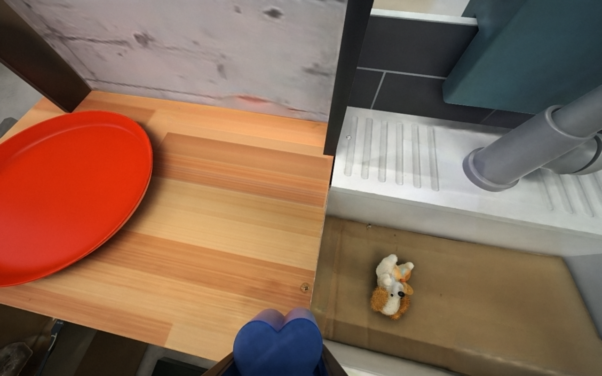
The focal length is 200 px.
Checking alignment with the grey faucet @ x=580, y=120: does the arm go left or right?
Right
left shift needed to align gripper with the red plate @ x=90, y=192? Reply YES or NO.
YES
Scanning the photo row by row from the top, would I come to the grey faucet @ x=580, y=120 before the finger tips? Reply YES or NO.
YES
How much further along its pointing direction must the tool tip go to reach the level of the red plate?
Approximately 0.125 m
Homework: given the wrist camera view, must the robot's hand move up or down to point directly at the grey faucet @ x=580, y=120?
Up
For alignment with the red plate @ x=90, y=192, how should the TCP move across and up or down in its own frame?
Left by 0.205 m / up by 0.038 m
